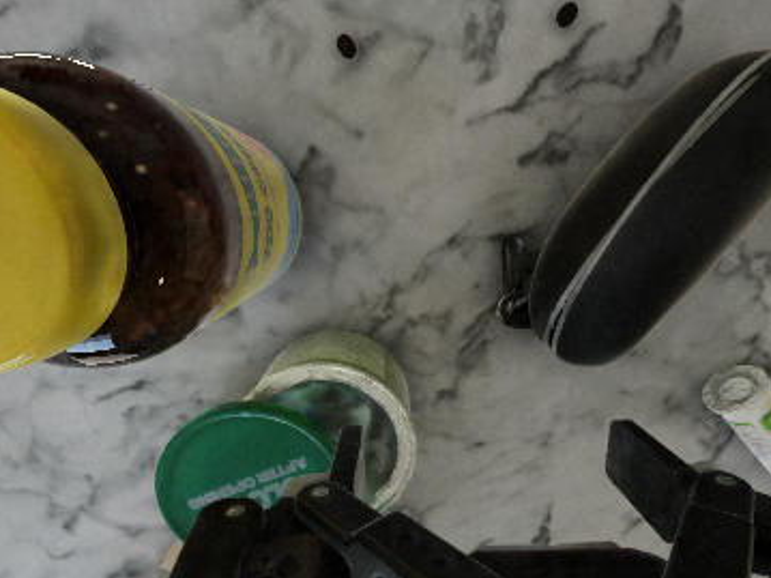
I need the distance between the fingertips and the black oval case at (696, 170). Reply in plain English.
The distance separating the black oval case from the fingertips is 12.8 cm.

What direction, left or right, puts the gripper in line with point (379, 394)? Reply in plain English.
From the hand's current position, point (379, 394) is to the left.

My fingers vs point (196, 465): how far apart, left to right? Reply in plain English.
The TCP must translate sideways to align with point (196, 465), by 11.9 cm left.

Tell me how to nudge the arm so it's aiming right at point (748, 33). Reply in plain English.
Depth aside, aligning with point (748, 33) needs a move of 14.4 cm right and 16.7 cm up.

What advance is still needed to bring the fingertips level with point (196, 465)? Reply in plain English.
For the fingertips to be even with point (196, 465), the arm must advance 2.9 cm.

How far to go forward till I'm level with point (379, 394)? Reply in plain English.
The gripper's remaining advance to be level with point (379, 394) is 3.6 cm.

